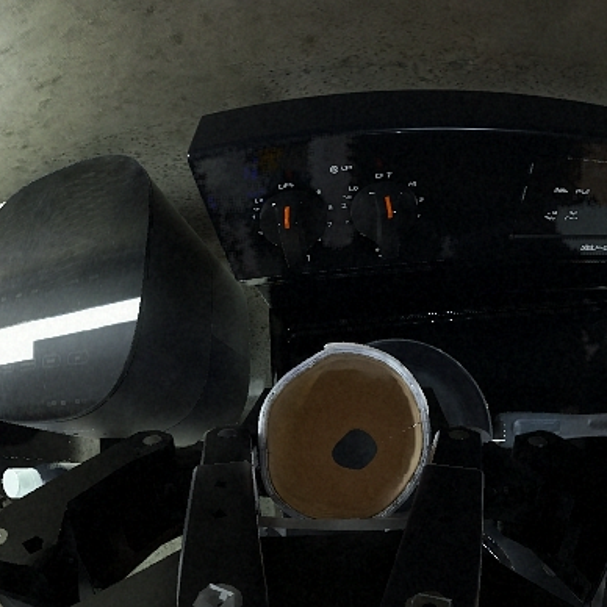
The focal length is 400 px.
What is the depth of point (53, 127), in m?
0.270
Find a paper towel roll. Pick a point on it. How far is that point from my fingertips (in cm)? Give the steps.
Where the fingertips would meet: at (349, 411), depth: about 14.2 cm
Paper towel roll: at (298, 445), depth: about 14.7 cm
Forward = object depth - fingertip depth = 14.7 - 14.2 = 0.5 cm
Right of the fingertips: about -2.0 cm
Down from the fingertips: about 1.4 cm
Distance = sqrt(forward^2 + right^2 + down^2) = sqrt(0.5^2 + (-2.0)^2 + 1.4^2) = 2.5 cm
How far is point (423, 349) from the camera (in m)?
0.414
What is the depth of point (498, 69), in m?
0.292
